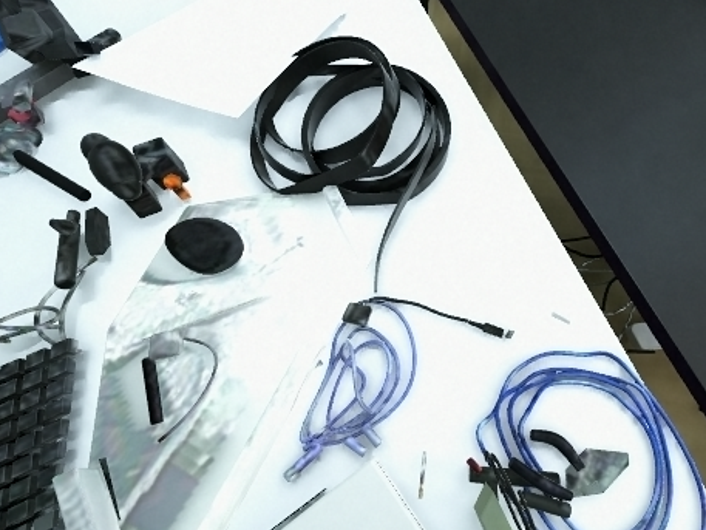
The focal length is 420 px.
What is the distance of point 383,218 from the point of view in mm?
526

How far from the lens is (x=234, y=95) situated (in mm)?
567

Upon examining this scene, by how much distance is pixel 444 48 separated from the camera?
62.5 centimetres

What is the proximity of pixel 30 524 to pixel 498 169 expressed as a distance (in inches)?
24.40

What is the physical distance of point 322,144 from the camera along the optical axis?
58.1cm

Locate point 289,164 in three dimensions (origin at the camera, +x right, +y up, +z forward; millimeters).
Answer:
(-71, 126, 574)

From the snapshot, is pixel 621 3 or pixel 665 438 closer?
pixel 665 438

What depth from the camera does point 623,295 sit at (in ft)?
3.740

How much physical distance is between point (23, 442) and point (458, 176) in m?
0.541

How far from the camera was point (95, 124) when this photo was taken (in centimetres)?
63.4

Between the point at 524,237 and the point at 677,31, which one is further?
the point at 677,31

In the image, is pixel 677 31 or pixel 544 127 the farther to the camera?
pixel 677 31

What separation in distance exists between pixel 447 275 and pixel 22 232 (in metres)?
0.514

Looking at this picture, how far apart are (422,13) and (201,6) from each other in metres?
0.318

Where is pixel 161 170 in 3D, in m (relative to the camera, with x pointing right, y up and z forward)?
(-0.216, 0.108, 0.549)

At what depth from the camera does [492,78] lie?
586mm

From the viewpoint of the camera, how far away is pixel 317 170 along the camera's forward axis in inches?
20.89
